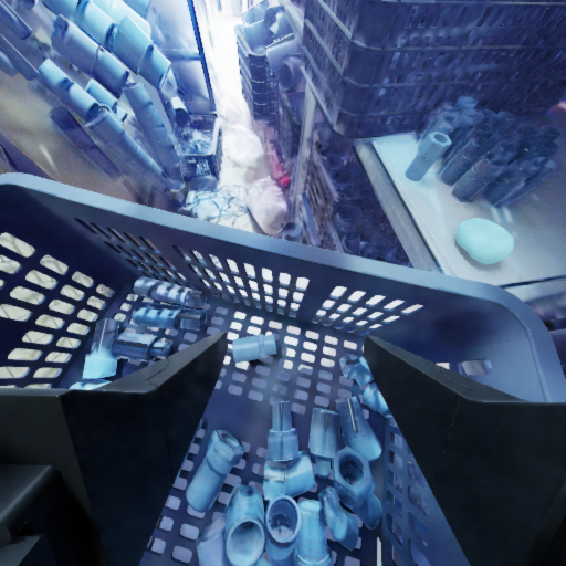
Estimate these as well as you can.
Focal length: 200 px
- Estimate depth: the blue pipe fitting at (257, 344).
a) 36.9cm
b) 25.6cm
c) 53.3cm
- b)
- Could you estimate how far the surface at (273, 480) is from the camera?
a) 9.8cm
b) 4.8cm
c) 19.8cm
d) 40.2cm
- c)
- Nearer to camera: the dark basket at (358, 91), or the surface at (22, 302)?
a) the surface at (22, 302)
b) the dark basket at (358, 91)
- a)
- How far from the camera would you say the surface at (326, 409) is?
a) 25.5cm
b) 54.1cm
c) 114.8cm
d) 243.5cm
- a)
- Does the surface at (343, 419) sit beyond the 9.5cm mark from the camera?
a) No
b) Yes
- b)
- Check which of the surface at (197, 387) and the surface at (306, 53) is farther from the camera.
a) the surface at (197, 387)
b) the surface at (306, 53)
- b)
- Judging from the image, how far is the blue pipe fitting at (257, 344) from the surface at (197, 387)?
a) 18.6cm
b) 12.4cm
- a)
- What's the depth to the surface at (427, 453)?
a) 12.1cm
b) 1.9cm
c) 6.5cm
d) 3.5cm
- c)
